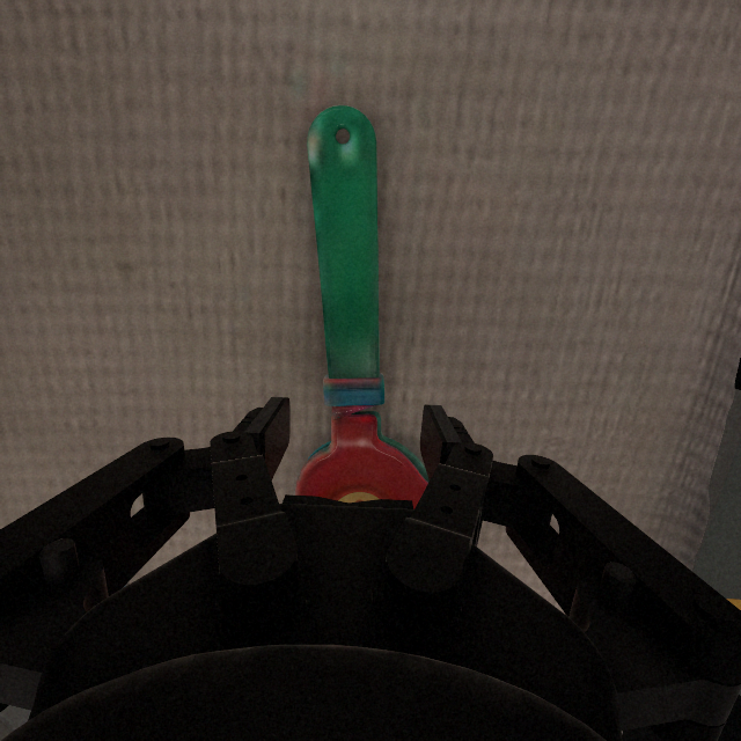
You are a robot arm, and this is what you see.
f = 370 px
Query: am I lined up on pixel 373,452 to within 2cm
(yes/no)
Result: no
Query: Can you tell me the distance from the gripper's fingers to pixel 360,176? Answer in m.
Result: I'd put it at 0.109m.
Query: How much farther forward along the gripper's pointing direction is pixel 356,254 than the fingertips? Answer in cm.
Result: Pixel 356,254 is 3.6cm ahead.
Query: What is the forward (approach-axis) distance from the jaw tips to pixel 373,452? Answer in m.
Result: Around 0.032m to go.
